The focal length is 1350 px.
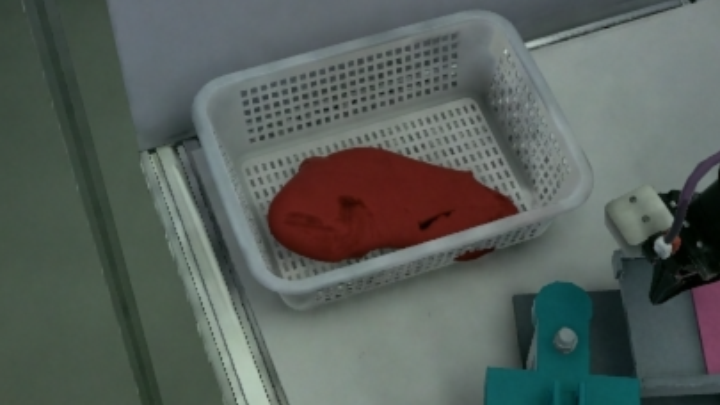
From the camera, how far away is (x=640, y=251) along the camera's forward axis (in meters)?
1.022

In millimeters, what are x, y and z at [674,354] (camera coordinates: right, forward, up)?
(287, 1219, -139)

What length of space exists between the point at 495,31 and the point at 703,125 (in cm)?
26.2

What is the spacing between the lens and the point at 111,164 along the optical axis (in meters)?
2.368

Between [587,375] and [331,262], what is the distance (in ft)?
0.969

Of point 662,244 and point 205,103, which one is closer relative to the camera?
point 662,244

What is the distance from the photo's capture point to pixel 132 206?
232.1cm

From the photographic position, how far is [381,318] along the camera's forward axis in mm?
1351

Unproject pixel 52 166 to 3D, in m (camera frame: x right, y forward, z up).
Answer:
(-0.529, 2.364, 0.063)

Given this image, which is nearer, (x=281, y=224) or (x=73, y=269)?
(x=281, y=224)

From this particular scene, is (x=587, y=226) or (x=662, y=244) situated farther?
(x=587, y=226)

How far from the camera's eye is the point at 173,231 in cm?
141.8

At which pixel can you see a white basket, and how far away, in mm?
(473, 64), 1473 mm

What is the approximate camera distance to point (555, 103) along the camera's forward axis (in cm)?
136.8

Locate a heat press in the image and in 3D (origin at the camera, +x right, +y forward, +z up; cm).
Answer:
(644,354), at (25.9, 121.8, -13.8)

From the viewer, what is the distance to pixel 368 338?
1.339 meters

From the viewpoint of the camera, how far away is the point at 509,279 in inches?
54.22

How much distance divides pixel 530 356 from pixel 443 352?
0.093 m

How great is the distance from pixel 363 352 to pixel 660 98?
18.18 inches
